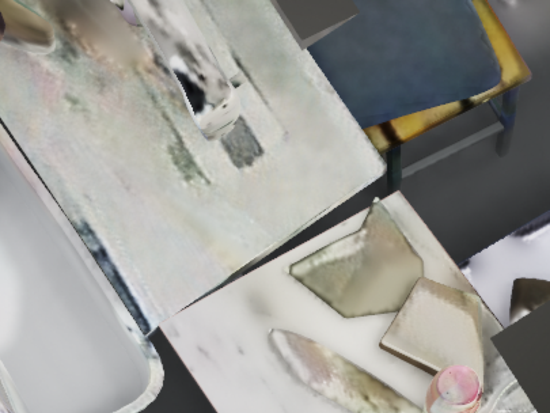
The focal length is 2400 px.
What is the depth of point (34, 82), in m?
4.480
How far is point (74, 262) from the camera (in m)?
4.507
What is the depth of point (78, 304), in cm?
453.8
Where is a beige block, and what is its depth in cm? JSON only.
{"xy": [424, 317], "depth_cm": 425.5}
